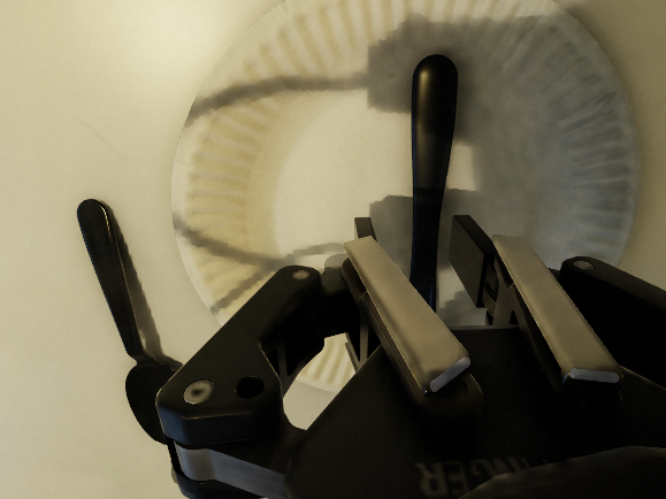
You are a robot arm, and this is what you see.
[INFO] more distant: the surface at (319,82) or the surface at (344,209): the surface at (344,209)
[INFO] the surface at (548,177) or the surface at (200,431) nearer camera: the surface at (200,431)
[INFO] the black spoon seen at (102,242) observed depth: 0.212 metres
